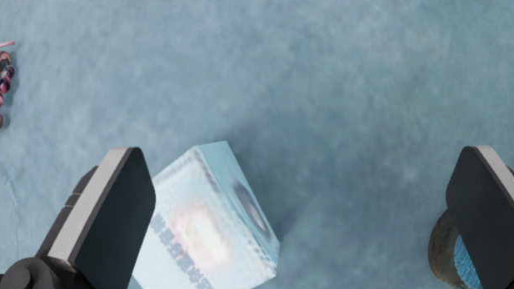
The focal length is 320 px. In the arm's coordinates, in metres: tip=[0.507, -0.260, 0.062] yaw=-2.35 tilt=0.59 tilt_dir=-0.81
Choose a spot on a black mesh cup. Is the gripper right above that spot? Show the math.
Black mesh cup: pixel (439, 232)
Where the gripper would land: (287, 141)
Error right in the picture ≈ 0.125 m
Error up in the picture ≈ -0.077 m
Picture right, in the arm's axes = (cos(yaw), sin(yaw)) = (cos(-2.35), sin(-2.35)) = (-0.703, -0.711)
Picture up, in the arm's axes = (-sin(yaw), cos(yaw)) = (0.711, -0.703)
Move = error right × picture right + error up × picture up = 0.125 × (-0.703, -0.711) + (-0.077) × (0.711, -0.703) = (-0.143, -0.035) m
New position = tip + move = (0.507, -0.260) + (-0.143, -0.035) = (0.364, -0.295) m
Length of the move = √((-0.143)² + (-0.035)²) = 0.147 m
Lined up (within 0.02 m)? 0.147 ≥ 0.02, so no
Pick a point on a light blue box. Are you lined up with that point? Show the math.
Light blue box: pixel (199, 191)
Where the gripper would land: (287, 141)
Error right in the picture ≈ -0.045 m
Error up in the picture ≈ -0.021 m
Picture right, in the arm's axes = (cos(yaw), sin(yaw)) = (cos(-2.35), sin(-2.35)) = (-0.703, -0.711)
Picture up, in the arm's axes = (-sin(yaw), cos(yaw)) = (0.711, -0.703)
Move = error right × picture right + error up × picture up = -0.045 × (-0.703, -0.711) + (-0.021) × (0.711, -0.703) = (0.017, 0.047) m
New position = tip + move = (0.507, -0.260) + (0.017, 0.047) = (0.524, -0.213) m
Length of the move = √(0.017² + 0.047²) = 0.050 m
Lined up (within 0.02 m)? 0.050 ≥ 0.02, so no
